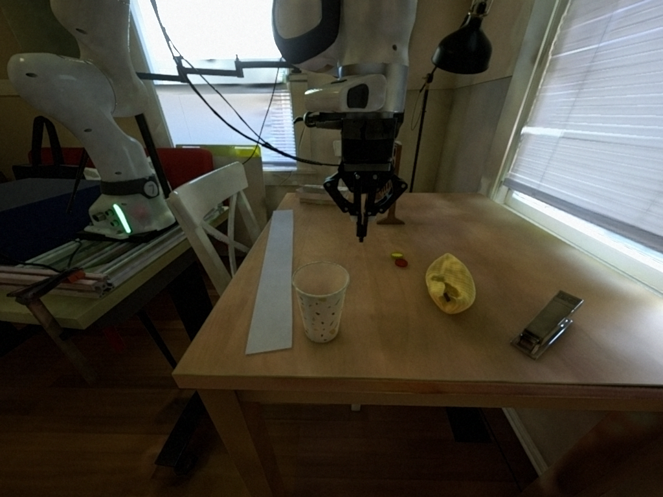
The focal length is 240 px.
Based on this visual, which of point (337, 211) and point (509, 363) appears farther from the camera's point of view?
point (337, 211)

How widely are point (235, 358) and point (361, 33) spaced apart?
1.488 feet

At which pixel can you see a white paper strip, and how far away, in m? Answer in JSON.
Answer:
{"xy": [265, 332], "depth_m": 0.409}

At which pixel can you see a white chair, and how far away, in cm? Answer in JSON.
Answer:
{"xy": [203, 195], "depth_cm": 70.7}

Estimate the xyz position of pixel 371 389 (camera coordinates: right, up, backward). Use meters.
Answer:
(0.060, -0.208, -0.351)

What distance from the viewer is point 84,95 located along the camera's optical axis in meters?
0.484

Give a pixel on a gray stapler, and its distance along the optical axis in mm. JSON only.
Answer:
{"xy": [551, 325], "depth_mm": 365}

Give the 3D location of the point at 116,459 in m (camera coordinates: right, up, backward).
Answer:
(-0.768, -0.752, -0.846)

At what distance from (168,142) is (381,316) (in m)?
1.984

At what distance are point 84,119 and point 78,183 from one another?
21.6cm

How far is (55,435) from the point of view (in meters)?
0.911

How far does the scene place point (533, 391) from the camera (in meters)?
0.342

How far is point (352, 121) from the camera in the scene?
0.300 m

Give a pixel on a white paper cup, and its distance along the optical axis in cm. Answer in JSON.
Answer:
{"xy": [324, 298], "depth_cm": 33.0}

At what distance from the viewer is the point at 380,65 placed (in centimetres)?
25.9

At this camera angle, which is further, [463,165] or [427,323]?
[463,165]

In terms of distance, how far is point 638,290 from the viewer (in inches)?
19.65

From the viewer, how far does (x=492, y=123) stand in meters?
1.091

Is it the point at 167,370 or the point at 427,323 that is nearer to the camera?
the point at 427,323

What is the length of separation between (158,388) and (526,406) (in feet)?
4.376

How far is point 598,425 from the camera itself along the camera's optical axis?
0.524 m
